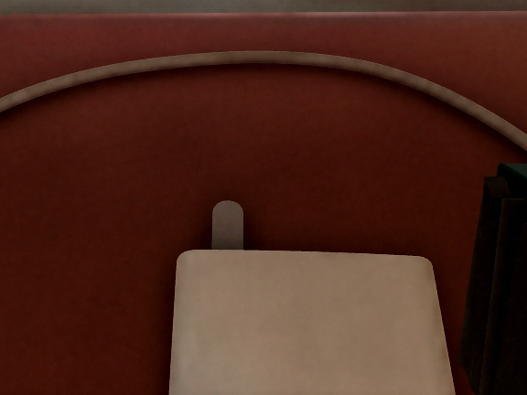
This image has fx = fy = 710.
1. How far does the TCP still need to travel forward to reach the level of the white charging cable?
10.7 centimetres.
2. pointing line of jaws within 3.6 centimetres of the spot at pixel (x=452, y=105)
No.
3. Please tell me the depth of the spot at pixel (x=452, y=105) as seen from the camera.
19.1 centimetres.
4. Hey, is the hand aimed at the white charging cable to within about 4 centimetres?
No.
